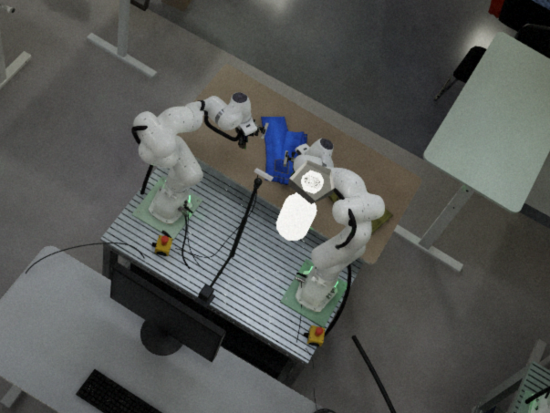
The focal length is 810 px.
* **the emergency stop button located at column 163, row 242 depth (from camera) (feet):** 12.3
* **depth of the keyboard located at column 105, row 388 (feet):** 11.1
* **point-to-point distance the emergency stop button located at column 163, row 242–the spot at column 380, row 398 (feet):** 5.2
